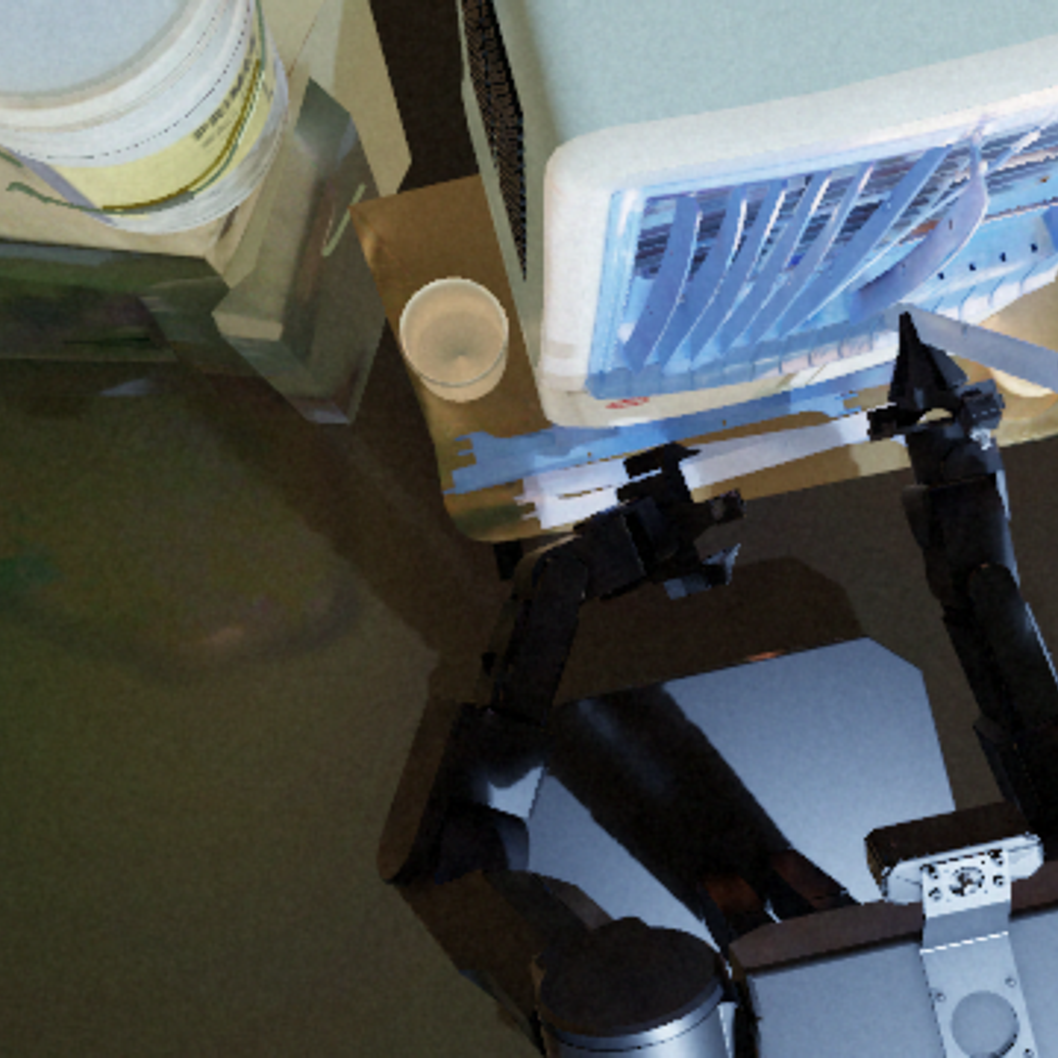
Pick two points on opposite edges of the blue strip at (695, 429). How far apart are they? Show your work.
Real size ≈ 46.7 cm
Edges: (453, 480), (846, 399)
Apparent size = √((846 − 453)² + (480 − 399)²) = 401 px
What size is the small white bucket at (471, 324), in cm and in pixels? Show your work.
Real size ≈ 13.2 cm
Edges: (454, 279), (454, 398)
Apparent size = 398 − 279 = 119 px
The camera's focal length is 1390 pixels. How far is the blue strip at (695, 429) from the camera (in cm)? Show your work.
Depth = focal length × real size / apparent size = 1390 × 46.7 / 401 = 161.9 cm
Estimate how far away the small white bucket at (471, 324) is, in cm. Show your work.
Depth = focal length × real size / apparent size = 1390 × 13.2 / 119 = 154.2 cm
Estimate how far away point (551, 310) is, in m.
1.07
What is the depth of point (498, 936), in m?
1.02
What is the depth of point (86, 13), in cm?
116.0
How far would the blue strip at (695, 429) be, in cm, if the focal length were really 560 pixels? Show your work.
Depth = focal length × real size / apparent size = 560 × 46.7 / 401 = 65.2 cm
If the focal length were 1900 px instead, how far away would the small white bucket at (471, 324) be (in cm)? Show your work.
Depth = focal length × real size / apparent size = 1900 × 13.2 / 119 = 210.8 cm
